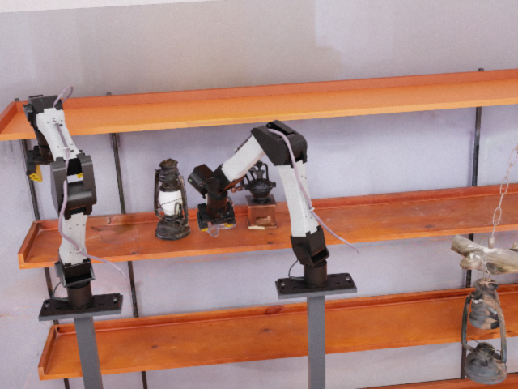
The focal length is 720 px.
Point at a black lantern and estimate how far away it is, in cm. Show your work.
Pixel: (173, 201)
Opposite edges: (168, 158), (173, 240)
Size in pixels = √((173 − 168)² + (240 − 158)²) = 82 px
Actual size ≈ 25.7 cm
Depth = focal length × actual size / size in pixels = 720 × 25.7 / 82 = 225.7 cm
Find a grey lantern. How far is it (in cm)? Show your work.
Pixel: (488, 304)
Opposite edges: (482, 278), (485, 384)
Size in pixels = √((485 − 482)² + (384 − 278)²) = 106 px
Actual size ≈ 35.1 cm
Depth = focal length × actual size / size in pixels = 720 × 35.1 / 106 = 238.4 cm
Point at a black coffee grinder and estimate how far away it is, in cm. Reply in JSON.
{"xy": [256, 217], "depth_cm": 236.4}
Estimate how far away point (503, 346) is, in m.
2.232
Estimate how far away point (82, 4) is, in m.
2.160
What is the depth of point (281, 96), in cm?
225.5
